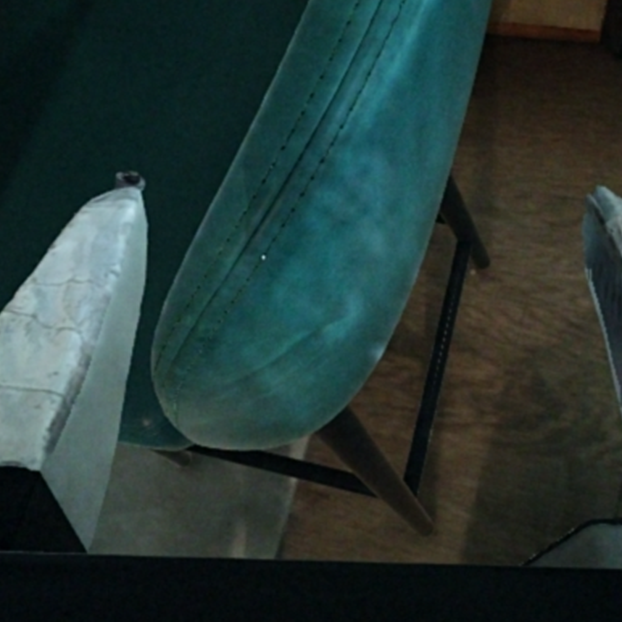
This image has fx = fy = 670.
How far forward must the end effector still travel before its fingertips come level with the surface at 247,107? about 274 millimeters
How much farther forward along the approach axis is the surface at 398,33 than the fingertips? about 56 millimeters
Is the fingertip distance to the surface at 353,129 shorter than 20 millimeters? no
